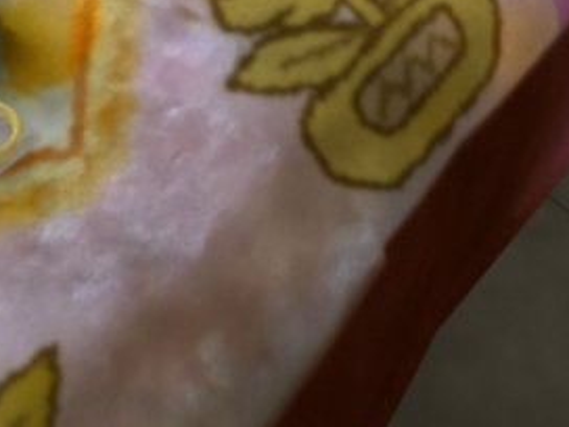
<question>Which one is closer to the lens, the spot at pixel 53,204 or the spot at pixel 423,287, in this image?</question>
<answer>The spot at pixel 53,204 is closest.</answer>
<question>Find the distance between the spot at pixel 461,32 and the camera.</question>
<answer>I'd estimate 89.7 centimeters.</answer>
<question>what depth is the spot at pixel 501,80 at</question>
<answer>92.4 centimeters or so.</answer>
